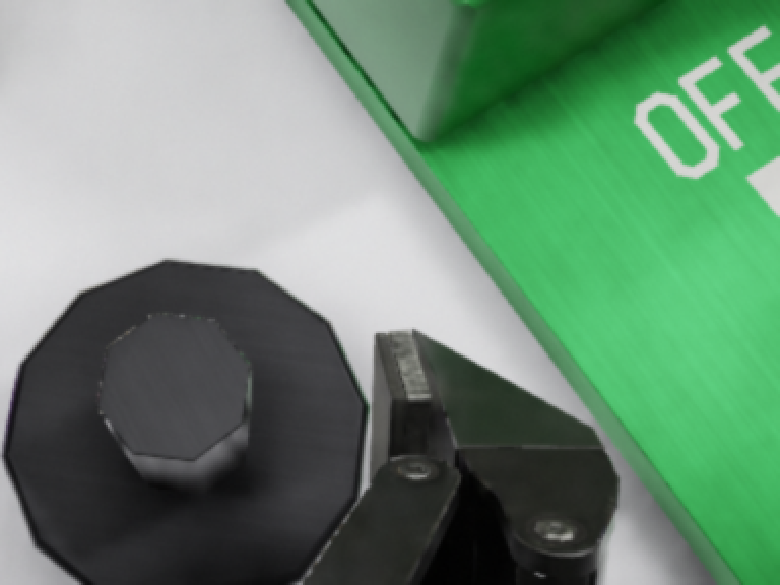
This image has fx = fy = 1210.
Q1. gripper to the point at column 59, row 155: go left or go right?
A1. left

Q2. How far is the point at column 764, row 468 laterally from where the fingertips are, in millimetres? Leave out the unit. Count left as positive.
A2. -99

Q3. Looking at the gripper, is the point at column 622, row 464 off to its left or its right?
A3. right

Q4. Tell me the distance from the viewpoint to the point at column 622, row 464. Give it in millimetres. Leave out the unit.
A4. 222

Q5. Would the point at column 764, row 468 remain out ahead of the end effector after it moves 80 millimetres forward? (yes/no)
A5. no

